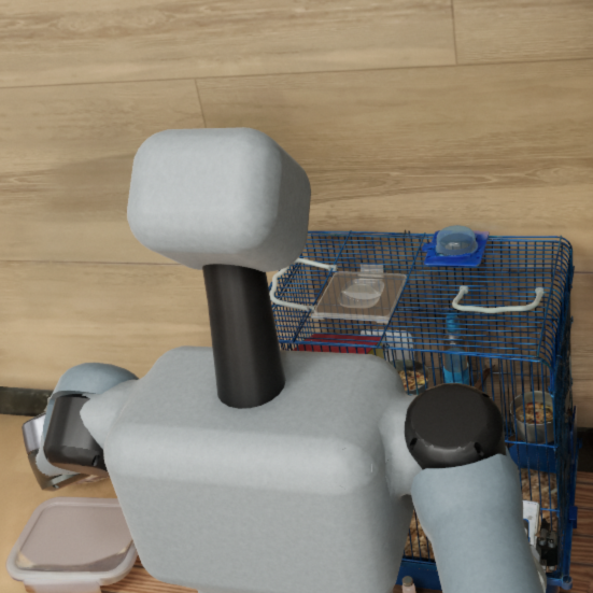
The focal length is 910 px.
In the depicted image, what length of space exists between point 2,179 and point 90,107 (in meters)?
0.300

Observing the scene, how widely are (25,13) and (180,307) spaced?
66.9 cm

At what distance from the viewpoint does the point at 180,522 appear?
3.137 ft

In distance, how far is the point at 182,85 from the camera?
1.666 m

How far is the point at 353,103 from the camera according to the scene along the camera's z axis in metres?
1.583

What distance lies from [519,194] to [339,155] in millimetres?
329

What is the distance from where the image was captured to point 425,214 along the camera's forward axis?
1.662 meters

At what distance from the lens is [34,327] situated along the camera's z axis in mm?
2137

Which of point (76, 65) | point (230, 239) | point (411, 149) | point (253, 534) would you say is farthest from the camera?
point (76, 65)

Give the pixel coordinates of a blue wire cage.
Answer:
(350, 291)

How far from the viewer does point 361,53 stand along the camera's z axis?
5.012 feet

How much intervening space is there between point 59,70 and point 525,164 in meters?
0.888

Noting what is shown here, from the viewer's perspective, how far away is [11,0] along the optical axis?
1.674 m

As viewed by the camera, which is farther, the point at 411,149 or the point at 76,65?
the point at 76,65

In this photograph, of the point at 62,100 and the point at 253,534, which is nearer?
the point at 253,534

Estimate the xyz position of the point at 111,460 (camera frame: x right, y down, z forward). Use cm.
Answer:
(-19.0, 16.7, 94.5)

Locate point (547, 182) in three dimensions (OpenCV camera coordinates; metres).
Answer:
(0.434, -0.197, 1.556)

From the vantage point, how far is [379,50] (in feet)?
4.970
